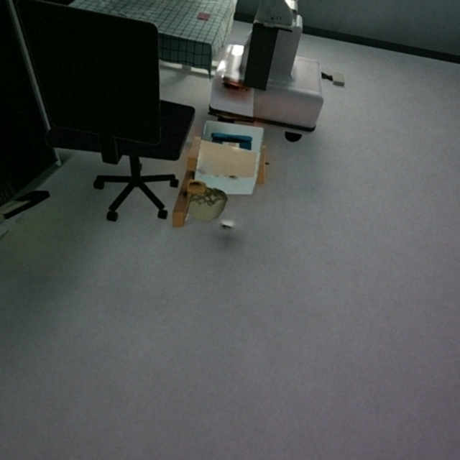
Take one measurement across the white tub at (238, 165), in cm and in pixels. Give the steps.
Physical size ≈ 33.0 cm
Edge pixels: (197, 153), (259, 163)
Size in pixels = √((259 - 197)² + (163 - 153)²) = 63 px
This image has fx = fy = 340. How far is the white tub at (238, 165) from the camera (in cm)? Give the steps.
Distance = focal length · physical size / size in pixels = 340 · 33.0 / 63 = 178.1 cm
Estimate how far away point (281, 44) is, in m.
2.089
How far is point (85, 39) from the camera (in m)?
1.041
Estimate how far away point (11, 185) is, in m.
1.715
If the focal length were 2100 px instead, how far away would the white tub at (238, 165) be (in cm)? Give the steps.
Distance = focal length · physical size / size in pixels = 2100 · 33.0 / 63 = 1100.0 cm
